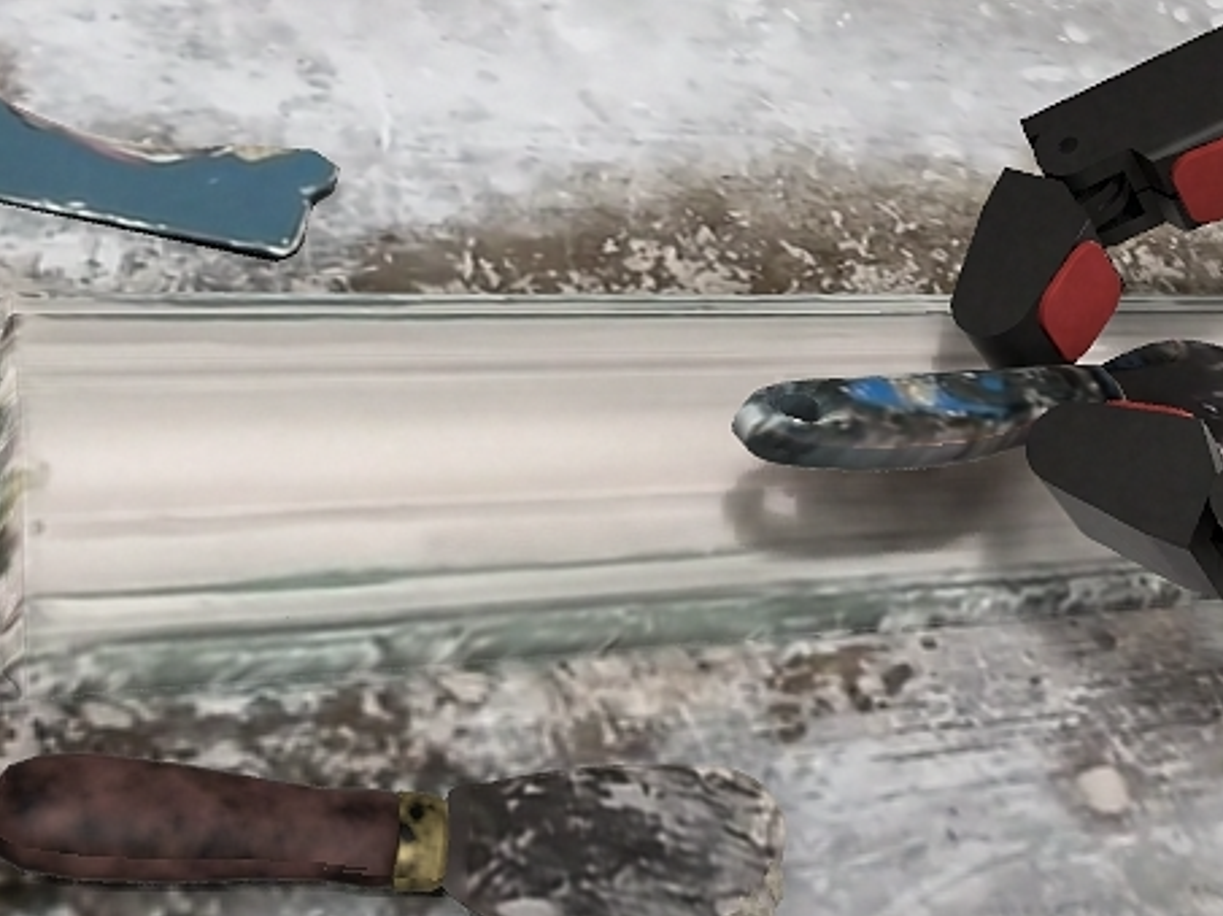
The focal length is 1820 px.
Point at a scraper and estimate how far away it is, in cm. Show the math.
Position in the image: (657, 828)
Endpoints: (3, 770), (782, 878)
Size in the image = √((782 - 3)² + (878 - 770)²) = 786 px
Physical size ≈ 19.5 cm
Depth = focal length · physical size / size in the image = 1820 · 19.5 / 786 = 45.2 cm
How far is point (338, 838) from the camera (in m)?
0.441
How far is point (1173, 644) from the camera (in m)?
0.591
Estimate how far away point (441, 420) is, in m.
0.510
